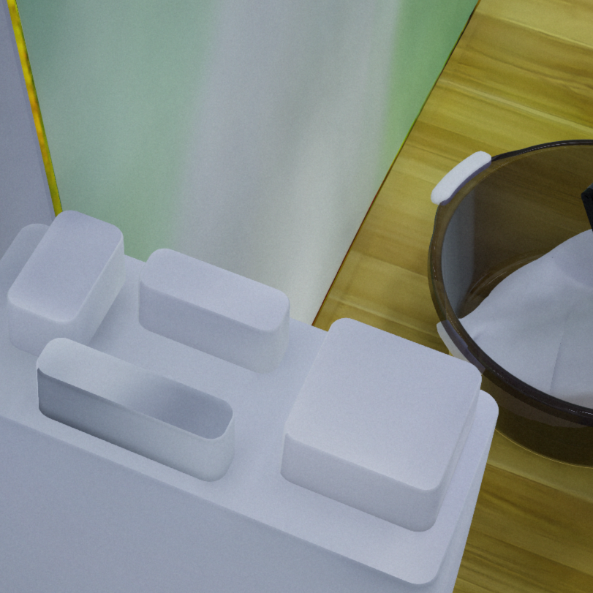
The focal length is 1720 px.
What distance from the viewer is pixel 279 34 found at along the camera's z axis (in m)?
1.533

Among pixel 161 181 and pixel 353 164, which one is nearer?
pixel 161 181

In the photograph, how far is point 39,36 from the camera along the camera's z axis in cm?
107.3

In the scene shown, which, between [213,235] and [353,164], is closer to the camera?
[213,235]

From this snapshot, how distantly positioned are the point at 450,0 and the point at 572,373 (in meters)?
0.613

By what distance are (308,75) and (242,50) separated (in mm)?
211

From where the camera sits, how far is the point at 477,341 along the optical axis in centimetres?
169.7

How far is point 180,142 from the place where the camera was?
135.1 centimetres

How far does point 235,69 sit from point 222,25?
63 millimetres

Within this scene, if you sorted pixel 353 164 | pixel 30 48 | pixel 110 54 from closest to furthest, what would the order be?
1. pixel 30 48
2. pixel 110 54
3. pixel 353 164

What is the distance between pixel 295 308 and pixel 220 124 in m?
0.383

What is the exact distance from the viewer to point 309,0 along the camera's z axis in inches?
62.83

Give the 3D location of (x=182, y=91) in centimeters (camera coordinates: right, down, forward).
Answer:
(-8.8, -15.8, 133.0)

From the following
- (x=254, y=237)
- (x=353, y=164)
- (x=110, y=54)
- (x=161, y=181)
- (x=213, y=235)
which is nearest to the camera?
(x=110, y=54)

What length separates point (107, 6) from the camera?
1.160 m

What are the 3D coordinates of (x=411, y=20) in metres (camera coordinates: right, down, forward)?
(0.130, -0.313, 1.951)

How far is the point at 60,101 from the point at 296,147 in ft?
1.839

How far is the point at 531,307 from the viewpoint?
173.7cm

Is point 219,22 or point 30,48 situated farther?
point 219,22

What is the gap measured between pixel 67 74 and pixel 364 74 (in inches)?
29.32

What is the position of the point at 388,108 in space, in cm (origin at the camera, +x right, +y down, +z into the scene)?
(10.4, -21.3, 194.6)

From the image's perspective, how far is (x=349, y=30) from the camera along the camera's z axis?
174.1 cm

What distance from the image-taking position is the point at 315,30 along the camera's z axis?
1.635 metres
